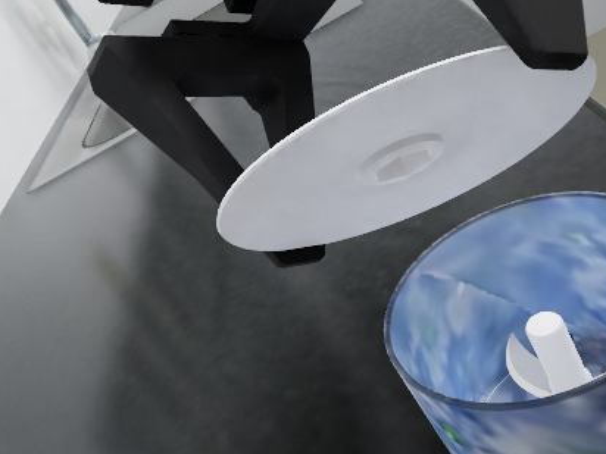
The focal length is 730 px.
For the spot at pixel (x=431, y=310) and the spot at pixel (x=355, y=124), whose distance to the camera is larger? spot at pixel (x=431, y=310)
Looking at this photo, is the spot at pixel (x=514, y=213) or the spot at pixel (x=347, y=152) farther from where the picture was taken? spot at pixel (x=514, y=213)
Please tell me the depth of the white round lid @ (x=424, y=113) as seen from the camera. Use inches. No need to be exact. Just the number. 5
What depth would a depth sensor at the camera report for the spot at pixel (x=499, y=243), in inches? No need to be exact. Just the number. 10
Given the spot at pixel (x=411, y=121) and the spot at pixel (x=496, y=385), return the one closer to the camera. spot at pixel (x=411, y=121)
Distance from the spot at pixel (x=499, y=243) to the spot at pixel (x=411, y=121), in inches? No need to be exact. Just the number. 5
I'm wondering how far the spot at pixel (x=347, y=152) is from the spot at pixel (x=514, y=213). Use inches. No need to be exact. Just the number. 5
